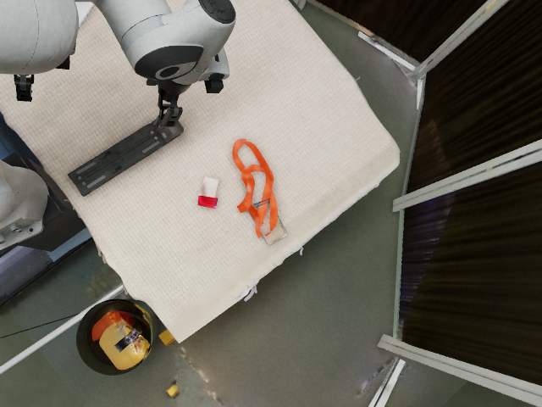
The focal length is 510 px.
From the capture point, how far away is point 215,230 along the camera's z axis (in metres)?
1.175

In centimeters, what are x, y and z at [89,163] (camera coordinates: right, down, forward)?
(-41.0, -9.1, 114.2)

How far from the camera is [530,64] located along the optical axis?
4.232 ft

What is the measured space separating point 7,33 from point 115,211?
26.60 inches

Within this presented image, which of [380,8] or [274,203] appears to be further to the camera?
[380,8]

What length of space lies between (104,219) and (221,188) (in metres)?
0.273

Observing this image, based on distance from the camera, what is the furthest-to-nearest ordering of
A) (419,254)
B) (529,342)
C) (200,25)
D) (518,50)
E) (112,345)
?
(419,254), (112,345), (518,50), (529,342), (200,25)

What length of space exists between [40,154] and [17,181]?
0.188m

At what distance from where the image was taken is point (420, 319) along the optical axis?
1638 mm

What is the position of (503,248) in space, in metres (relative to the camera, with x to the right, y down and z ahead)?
(0.569, 0.109, 1.240)

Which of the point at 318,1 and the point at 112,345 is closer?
the point at 112,345

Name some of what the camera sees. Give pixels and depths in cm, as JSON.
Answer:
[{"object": "yellow snack pack", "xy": [121, 342], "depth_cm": 154.0}, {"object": "dark grey folded stand", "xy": [126, 153], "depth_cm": 115.7}, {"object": "orange snack pack", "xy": [111, 315], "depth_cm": 157.3}, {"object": "clear plastic card sleeve", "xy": [274, 234], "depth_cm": 119.0}]

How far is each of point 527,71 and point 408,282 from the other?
0.801 meters

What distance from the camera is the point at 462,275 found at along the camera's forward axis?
1412 mm

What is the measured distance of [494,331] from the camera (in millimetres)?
1228

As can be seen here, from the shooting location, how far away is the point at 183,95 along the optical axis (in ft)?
3.978

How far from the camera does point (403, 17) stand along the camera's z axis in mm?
1840

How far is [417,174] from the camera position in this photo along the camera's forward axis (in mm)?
1853
